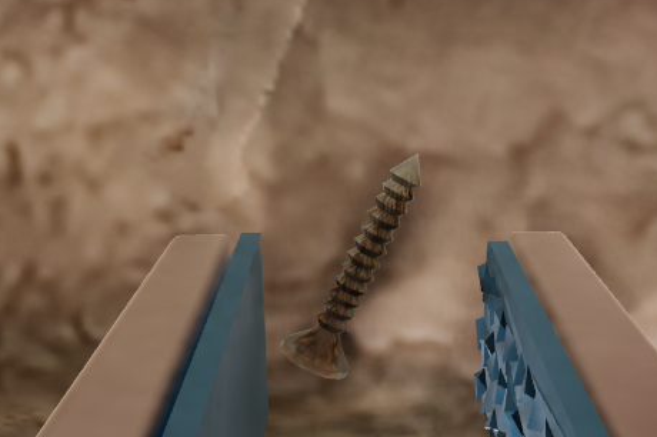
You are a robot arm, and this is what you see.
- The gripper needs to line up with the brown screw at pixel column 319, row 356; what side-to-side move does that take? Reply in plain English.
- 0.6cm to the left, roughly.
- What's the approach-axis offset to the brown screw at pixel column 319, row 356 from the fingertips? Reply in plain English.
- 0.9cm more.
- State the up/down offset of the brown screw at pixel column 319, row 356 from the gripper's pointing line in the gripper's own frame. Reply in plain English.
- Go 0.8cm down.
